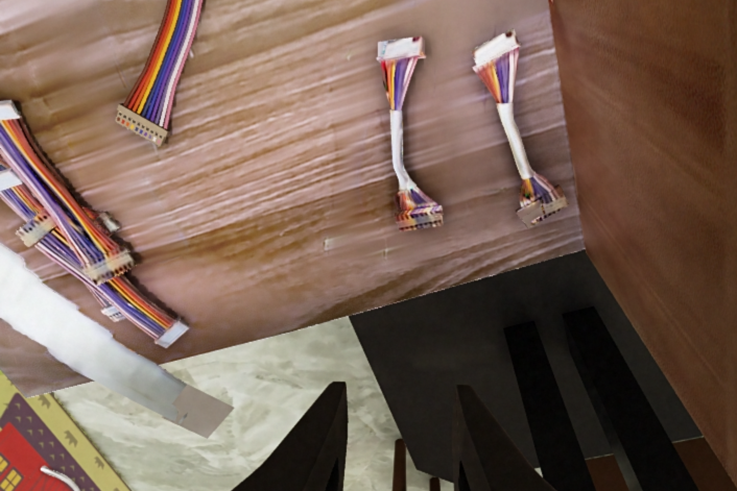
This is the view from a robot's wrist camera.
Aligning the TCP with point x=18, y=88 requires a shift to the left.
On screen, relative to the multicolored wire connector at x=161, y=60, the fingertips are lower.
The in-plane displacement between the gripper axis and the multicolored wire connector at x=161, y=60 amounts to 12.3 cm left and 4.2 cm up.
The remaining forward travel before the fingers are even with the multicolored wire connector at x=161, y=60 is 19.2 cm.
